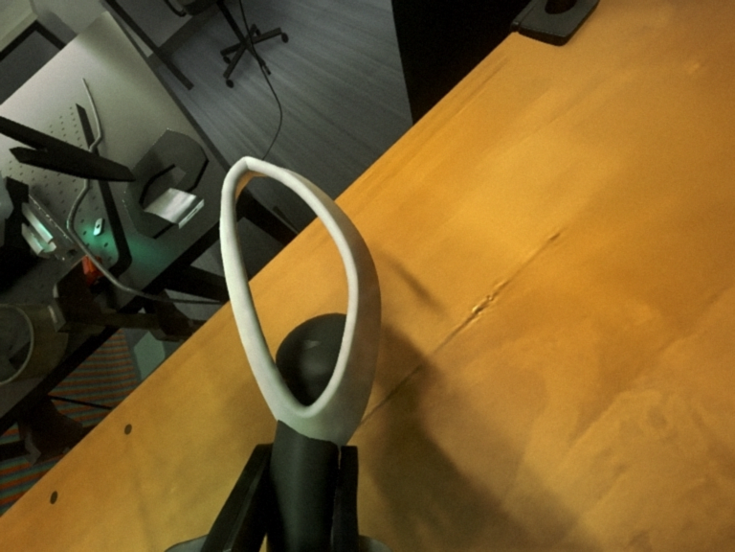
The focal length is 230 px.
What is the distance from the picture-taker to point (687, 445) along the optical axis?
10.5cm

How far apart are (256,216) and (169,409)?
69.3 cm

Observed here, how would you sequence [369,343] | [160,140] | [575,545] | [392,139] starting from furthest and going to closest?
[392,139] → [160,140] → [575,545] → [369,343]

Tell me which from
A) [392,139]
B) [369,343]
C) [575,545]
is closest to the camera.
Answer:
[369,343]

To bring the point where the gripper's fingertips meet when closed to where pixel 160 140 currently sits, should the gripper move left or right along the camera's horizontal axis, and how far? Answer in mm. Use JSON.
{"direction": "left", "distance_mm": 275}

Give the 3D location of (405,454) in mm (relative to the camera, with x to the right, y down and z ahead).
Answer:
(22, 103, 133)

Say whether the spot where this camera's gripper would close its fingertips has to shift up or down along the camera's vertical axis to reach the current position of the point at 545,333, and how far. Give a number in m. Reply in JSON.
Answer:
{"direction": "up", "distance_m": 0.039}

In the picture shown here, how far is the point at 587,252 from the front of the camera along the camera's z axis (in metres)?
0.139

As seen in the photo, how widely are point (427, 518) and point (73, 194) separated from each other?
562 millimetres

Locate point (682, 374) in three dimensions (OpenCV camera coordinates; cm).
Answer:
(15.5, 4.8, 11.3)

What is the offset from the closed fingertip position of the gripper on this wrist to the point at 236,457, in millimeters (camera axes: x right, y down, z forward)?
(-68, 52, 72)

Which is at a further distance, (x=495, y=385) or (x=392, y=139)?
(x=392, y=139)

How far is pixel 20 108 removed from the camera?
55.2 centimetres

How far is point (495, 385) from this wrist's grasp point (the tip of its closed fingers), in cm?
10.6

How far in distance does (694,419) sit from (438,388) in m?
0.114

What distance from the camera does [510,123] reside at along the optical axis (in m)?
0.178

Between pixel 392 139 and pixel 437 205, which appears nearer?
pixel 437 205

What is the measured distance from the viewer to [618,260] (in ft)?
0.438

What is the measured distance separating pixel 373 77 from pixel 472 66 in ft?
4.950

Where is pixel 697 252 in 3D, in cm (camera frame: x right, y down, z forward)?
(18.0, -1.3, 12.5)

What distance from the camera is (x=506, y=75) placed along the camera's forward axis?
0.192 m

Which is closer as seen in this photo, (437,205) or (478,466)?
(478,466)

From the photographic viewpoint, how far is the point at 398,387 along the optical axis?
14.4 cm

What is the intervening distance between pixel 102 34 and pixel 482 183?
38.23 inches

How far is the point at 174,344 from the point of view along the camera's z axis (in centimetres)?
119.9

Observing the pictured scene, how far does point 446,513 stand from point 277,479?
4.03 inches

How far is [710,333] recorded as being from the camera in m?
0.114
